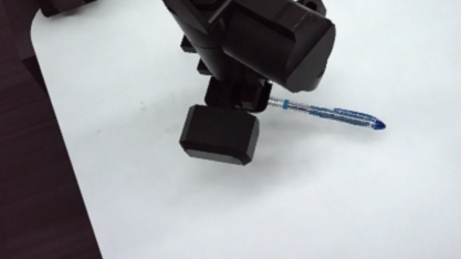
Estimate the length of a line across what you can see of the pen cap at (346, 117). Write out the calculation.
Physical span ≈ 6.3 cm
Opposite edges: (321, 112), (385, 125)
Span in the image = √((385 − 321)² + (125 − 112)²) = 65 px
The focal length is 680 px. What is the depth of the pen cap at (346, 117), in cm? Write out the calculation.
Distance = focal length × physical span / span in the image = 680 × 6.3 / 65 = 65.9 cm
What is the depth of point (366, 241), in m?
0.655
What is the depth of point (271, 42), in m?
0.457
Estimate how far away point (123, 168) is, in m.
0.683
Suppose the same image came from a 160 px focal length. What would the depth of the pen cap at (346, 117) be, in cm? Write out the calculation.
Distance = focal length × physical span / span in the image = 160 × 6.3 / 65 = 15.5 cm
